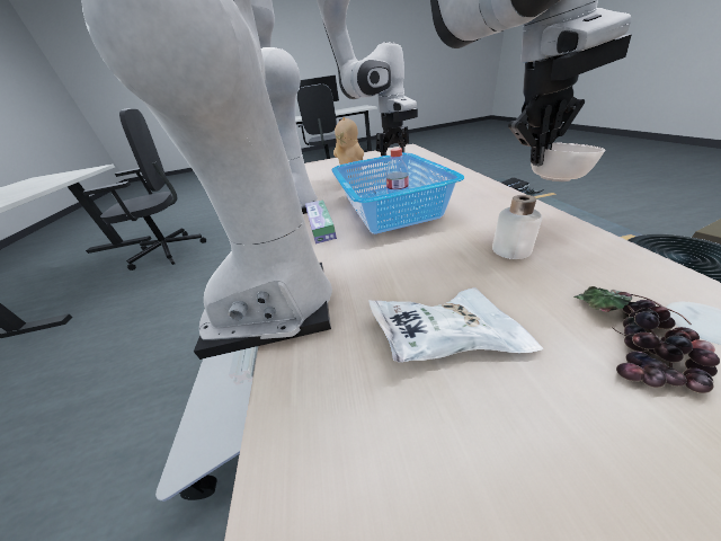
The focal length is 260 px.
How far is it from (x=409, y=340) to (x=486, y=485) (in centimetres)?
15.6

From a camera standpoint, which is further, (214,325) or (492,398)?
(214,325)

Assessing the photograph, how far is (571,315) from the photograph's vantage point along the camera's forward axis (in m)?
0.374

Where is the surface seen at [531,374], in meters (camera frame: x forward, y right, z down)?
(0.311, 0.206, 0.126)

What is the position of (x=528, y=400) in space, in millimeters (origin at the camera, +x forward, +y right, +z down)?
(287, 188, 145)

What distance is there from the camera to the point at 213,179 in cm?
28.3

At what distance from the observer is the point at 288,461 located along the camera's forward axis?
0.269 m

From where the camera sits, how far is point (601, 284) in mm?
414

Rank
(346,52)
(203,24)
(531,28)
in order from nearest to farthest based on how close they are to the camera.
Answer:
(203,24) → (531,28) → (346,52)

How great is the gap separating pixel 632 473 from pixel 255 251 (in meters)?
0.448

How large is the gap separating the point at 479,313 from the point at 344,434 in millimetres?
245

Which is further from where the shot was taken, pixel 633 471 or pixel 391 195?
pixel 391 195

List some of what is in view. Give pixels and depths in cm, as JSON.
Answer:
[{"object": "bowl", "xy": [584, 157], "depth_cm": 45.8}, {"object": "frosted bottle", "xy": [519, 246], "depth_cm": 47.4}, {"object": "blue basket", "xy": [367, 206], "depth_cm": 57.8}, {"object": "white snack bag", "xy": [453, 329], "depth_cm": 33.9}]

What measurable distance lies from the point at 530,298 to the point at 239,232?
1.451ft

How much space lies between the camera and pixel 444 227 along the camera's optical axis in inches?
24.87

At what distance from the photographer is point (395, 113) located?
0.826m

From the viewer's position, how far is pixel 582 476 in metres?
0.231

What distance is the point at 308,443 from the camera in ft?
0.920
